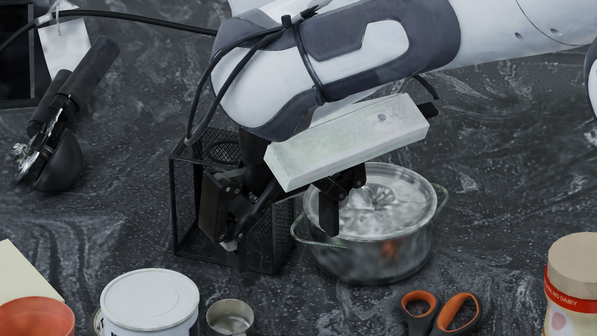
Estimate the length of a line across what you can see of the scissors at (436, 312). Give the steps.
Actual size: about 7.3 cm
Edge pixels: (401, 312), (483, 312)
Size in the image = 483 - 401 = 82 px
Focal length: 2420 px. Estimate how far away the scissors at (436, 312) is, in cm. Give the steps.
Depth = focal length * actual size / size in the image = 2420 * 7.3 / 82 = 215.4 cm
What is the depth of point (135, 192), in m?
2.335
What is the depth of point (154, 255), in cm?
224.9
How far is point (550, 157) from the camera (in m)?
2.371
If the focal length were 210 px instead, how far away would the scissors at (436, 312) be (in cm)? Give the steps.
Depth = focal length * actual size / size in the image = 210 * 7.3 / 82 = 18.7 cm
